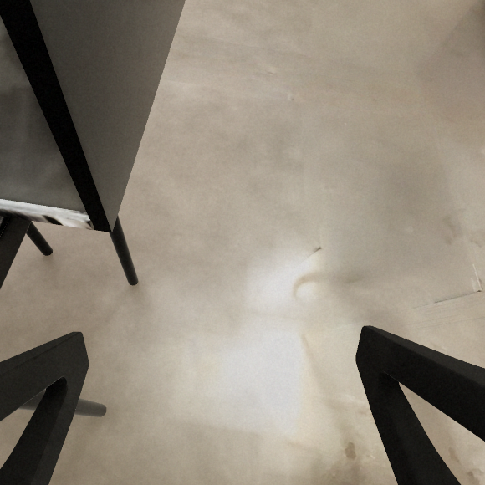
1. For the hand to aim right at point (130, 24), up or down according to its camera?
Up.
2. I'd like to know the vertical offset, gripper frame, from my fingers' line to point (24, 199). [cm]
Up by 1.7 centimetres.
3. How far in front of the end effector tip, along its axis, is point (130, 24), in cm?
17.3 centimetres.
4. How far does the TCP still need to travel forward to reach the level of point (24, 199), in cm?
13.6 centimetres.
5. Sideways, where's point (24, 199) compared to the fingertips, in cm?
Left by 13.6 centimetres.
